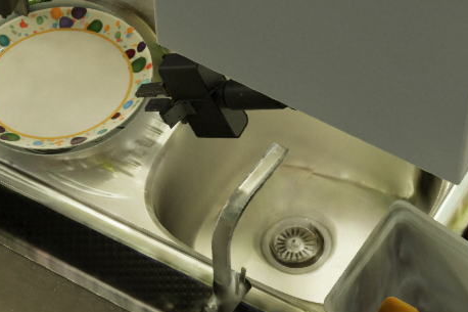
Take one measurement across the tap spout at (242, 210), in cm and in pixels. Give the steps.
Actual span ≈ 20.2 cm
Endpoints: (213, 274), (273, 143)
Span in pixels = √((273 − 213)² + (274 − 143)²) = 144 px
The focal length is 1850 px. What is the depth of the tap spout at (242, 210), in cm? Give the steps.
Distance = focal length × actual span / span in pixels = 1850 × 20.2 / 144 = 259.5 cm
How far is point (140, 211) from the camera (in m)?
2.808
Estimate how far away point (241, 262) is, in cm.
296.9
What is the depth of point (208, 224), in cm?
300.1
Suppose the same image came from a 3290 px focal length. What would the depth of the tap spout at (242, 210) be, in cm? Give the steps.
Distance = focal length × actual span / span in pixels = 3290 × 20.2 / 144 = 461.5 cm
